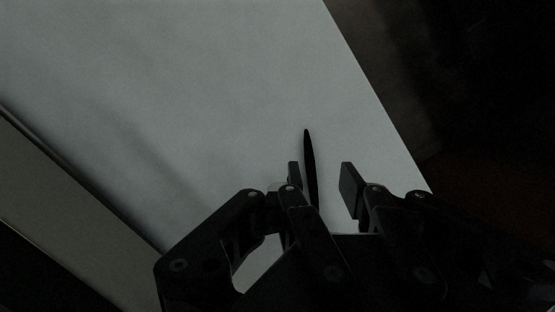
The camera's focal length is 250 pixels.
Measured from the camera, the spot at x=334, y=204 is 0.254 meters away.
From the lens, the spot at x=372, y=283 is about 0.074 meters away.
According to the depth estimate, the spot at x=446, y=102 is 1.066 meters from the camera.
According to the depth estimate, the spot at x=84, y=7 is 0.190 meters from the camera.
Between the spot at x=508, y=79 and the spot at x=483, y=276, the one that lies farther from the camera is the spot at x=508, y=79.
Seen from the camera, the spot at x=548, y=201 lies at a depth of 0.647 meters.
